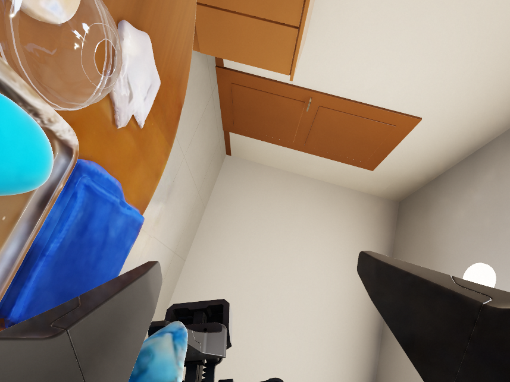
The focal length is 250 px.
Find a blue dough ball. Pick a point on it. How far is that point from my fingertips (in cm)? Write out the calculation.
Where the fingertips would meet: pixel (262, 268), depth ≈ 11.0 cm
Blue dough ball: pixel (2, 158), depth ≈ 12.8 cm
Forward = object depth - fingertip depth = 12.8 - 11.0 = 1.8 cm
Right of the fingertips ≈ -13.1 cm
Down from the fingertips ≈ -5.2 cm
Total distance = sqrt(forward^2 + right^2 + down^2) = sqrt(1.8^2 + (-13.1)^2 + (-5.2)^2) = 14.2 cm
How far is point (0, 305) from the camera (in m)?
0.190
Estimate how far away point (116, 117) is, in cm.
25.4
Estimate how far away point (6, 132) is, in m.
0.127
